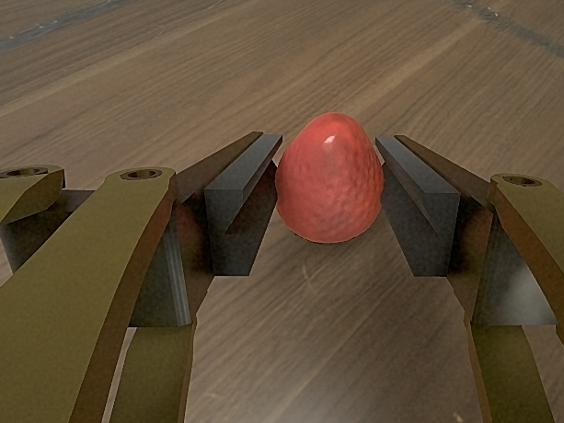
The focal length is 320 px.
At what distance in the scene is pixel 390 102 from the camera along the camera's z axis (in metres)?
0.246

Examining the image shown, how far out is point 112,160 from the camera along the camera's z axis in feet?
0.800

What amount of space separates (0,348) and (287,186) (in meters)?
0.088

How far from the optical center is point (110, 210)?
1.71 inches

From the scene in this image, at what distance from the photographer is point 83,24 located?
0.324m

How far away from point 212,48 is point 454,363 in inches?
11.85

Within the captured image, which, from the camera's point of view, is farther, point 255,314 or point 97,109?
point 97,109

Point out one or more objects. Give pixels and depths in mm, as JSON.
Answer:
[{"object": "red strawberry", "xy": [334, 177], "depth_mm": 95}]

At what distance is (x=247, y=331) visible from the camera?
179 millimetres

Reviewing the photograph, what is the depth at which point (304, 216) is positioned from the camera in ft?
0.359

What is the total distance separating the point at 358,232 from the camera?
11.6cm

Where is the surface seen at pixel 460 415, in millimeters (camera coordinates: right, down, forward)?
(87, 97, 147)

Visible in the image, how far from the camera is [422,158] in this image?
8.6 cm

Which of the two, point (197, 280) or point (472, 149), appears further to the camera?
point (472, 149)

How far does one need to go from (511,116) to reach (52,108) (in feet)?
1.156

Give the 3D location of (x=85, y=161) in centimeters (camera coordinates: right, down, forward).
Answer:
(-12.7, -3.6, 24.6)

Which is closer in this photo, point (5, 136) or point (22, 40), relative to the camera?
point (5, 136)

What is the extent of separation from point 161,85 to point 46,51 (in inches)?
4.36
